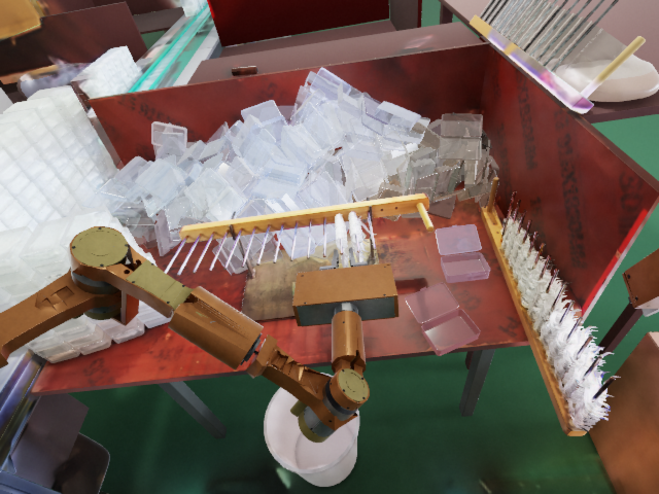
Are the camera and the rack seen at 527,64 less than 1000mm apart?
yes
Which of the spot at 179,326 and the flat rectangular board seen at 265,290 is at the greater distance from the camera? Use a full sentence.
Of the spot at 179,326 and the flat rectangular board seen at 265,290, the more remote from the camera is the flat rectangular board seen at 265,290.
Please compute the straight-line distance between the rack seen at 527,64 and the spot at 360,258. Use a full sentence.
Between the rack seen at 527,64 and the spot at 360,258, the distance is 477mm.
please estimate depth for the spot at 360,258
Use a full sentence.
From where the picture was taken, the spot at 360,258 is about 696mm away.
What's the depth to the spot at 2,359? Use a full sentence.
The depth at the spot at 2,359 is 377mm.
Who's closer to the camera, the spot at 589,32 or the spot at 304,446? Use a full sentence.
Of the spot at 589,32 and the spot at 304,446, the shallower in depth is the spot at 589,32.
